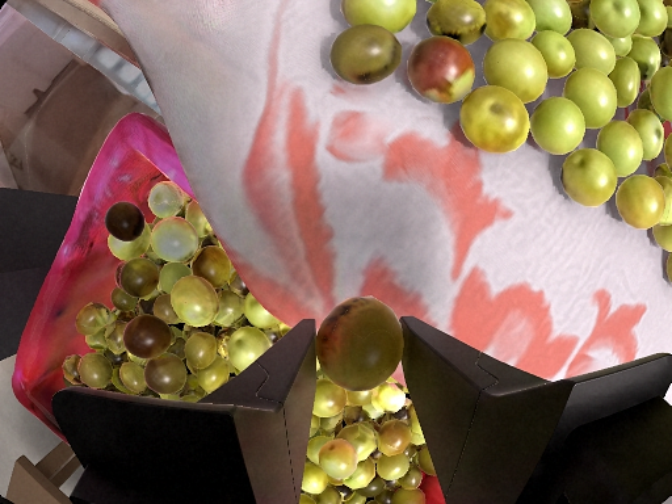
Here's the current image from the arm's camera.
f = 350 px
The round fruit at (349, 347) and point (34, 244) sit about 14.4 in from each other.
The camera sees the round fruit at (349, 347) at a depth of 3.5 in.
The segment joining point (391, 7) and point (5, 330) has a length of 16.8 in.
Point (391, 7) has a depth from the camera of 4.9 in.
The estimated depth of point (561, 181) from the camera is 6.2 in.
